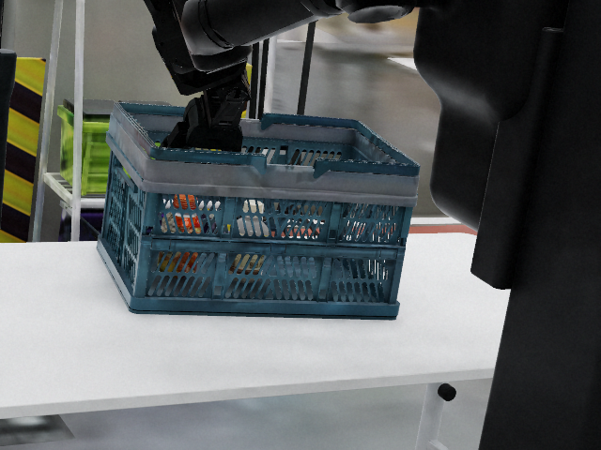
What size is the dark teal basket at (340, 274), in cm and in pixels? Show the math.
True span ~ 50.0 cm
Edge pixels: (104, 206), (409, 227)
Apparent span = sqrt((409 - 104)**2 + (227 - 206)**2) = 306 px
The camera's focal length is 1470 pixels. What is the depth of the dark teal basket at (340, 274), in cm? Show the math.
Distance from the camera = focal length * true span / apparent span = 1470 * 50.0 / 306 = 240.2 cm
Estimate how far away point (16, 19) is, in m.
3.903
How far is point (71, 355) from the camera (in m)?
2.010
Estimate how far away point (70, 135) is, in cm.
385.5
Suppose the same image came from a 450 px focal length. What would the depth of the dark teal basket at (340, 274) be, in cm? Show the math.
Distance from the camera = focal length * true span / apparent span = 450 * 50.0 / 306 = 73.5 cm
